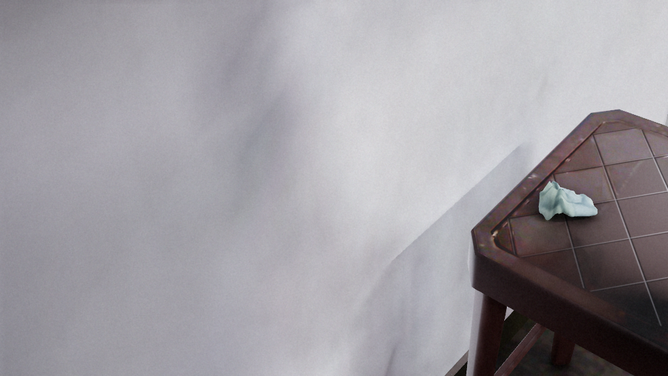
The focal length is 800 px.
1. Distance from pixel x=622, y=267 to the crumpled light blue cloth at x=548, y=204?
A: 11.0 cm B: 18.1 cm C: 6.8 cm
A: 11.0 cm
2. If I'm looking through this camera, how far away is the crumpled light blue cloth at x=548, y=204?
A: 92.5 cm B: 182.7 cm C: 23.7 cm D: 46.9 cm
A: 92.5 cm
3. How far from pixel x=545, y=269 is pixel x=529, y=212?
A: 2.3 cm B: 1.1 cm C: 9.6 cm D: 4.7 cm
C: 9.6 cm
4. I need to know if pixel x=665, y=149 is closer than 40 cm to the camera.
A: No B: Yes
A: No
